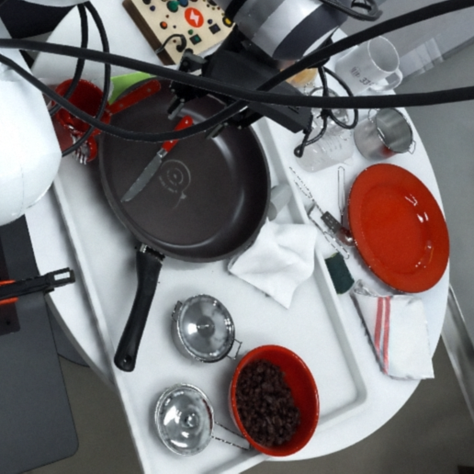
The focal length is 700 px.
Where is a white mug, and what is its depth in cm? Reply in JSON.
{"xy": [376, 56], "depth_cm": 141.2}
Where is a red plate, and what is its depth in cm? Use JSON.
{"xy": [396, 231], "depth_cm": 135.6}
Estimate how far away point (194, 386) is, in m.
1.025
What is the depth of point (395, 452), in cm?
213.5
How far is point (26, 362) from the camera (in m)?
0.796
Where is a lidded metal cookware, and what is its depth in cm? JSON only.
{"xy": [175, 411], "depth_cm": 98.8}
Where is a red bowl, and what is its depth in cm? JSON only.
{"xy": [309, 405], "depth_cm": 108.7}
